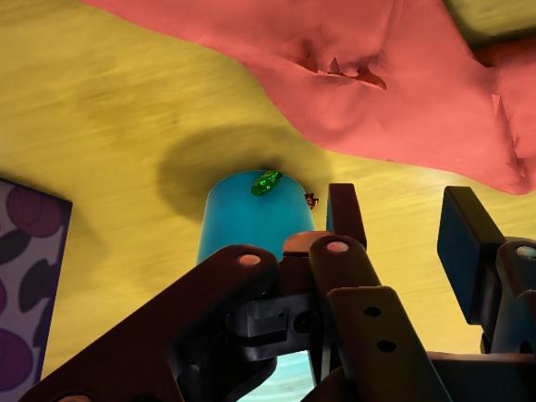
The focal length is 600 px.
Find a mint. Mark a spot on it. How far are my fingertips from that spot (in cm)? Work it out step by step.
Where the fingertips would meet: at (395, 215), depth ≈ 17.1 cm
Mint: at (264, 180), depth ≈ 31.9 cm
Forward = object depth - fingertip depth = 31.9 - 17.1 = 14.8 cm
Right of the fingertips ≈ -4.3 cm
Down from the fingertips ≈ -1.3 cm
Total distance = √(forward² + right² + down²) = √(14.8² + (-4.3)² + (-1.3)²) = 15.5 cm
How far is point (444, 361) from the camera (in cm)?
9.6
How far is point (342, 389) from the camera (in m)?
0.089
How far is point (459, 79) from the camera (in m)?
0.265
